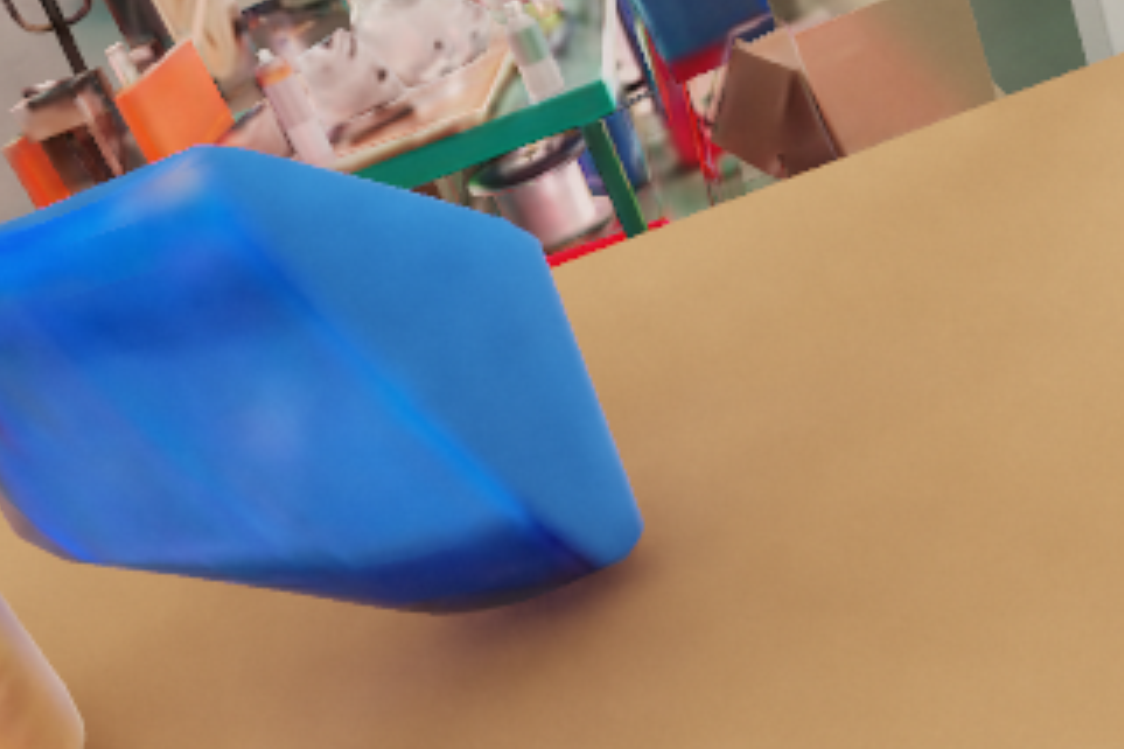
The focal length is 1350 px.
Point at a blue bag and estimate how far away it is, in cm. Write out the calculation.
Location: (467, 400)
Opposite edges: (190, 577), (254, 151)
Size in pixels = √((254 − 190)² + (577 − 151)²) = 431 px
True size ≈ 8.8 cm
Distance = focal length × true size / size in pixels = 1350 × 8.8 / 431 = 27.6 cm
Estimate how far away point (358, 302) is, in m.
0.250
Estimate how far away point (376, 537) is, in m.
0.264
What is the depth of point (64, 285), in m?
0.248
